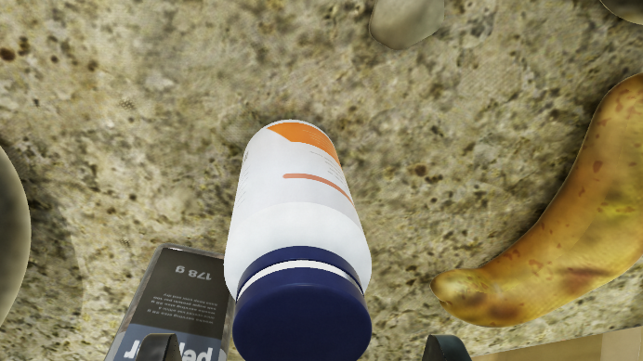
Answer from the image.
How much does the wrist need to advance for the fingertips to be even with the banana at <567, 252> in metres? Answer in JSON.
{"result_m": 0.080}

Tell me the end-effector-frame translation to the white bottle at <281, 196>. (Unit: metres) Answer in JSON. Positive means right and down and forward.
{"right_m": -0.005, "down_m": -0.020, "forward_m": 0.036}

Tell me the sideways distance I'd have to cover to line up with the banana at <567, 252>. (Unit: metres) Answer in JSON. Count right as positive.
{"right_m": 0.145}

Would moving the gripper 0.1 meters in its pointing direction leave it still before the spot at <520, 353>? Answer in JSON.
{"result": true}

